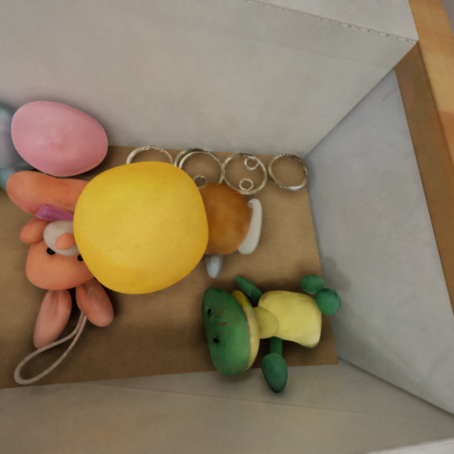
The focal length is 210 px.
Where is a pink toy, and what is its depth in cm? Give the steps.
Pixel: (73, 143)
Endpoints: (46, 173), (69, 106)
Size in pixels = √((69 - 46)² + (173 - 106)²) = 71 px
Physical size ≈ 4.2 cm
Depth = focal length × physical size / size in pixels = 210 × 4.2 / 71 = 12.4 cm
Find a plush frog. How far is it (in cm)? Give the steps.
Pixel: (245, 327)
Endpoints: (206, 336), (320, 332)
Size in pixels = √((320 - 206)² + (336 - 332)²) = 114 px
Physical size ≈ 5.8 cm
Depth = focal length × physical size / size in pixels = 210 × 5.8 / 114 = 10.7 cm
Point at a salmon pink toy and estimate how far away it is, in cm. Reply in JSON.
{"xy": [63, 268], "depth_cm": 10.1}
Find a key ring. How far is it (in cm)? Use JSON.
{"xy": [183, 153], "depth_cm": 16.3}
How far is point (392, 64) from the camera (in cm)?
10.3
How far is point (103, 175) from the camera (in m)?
0.080
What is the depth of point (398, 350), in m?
0.097
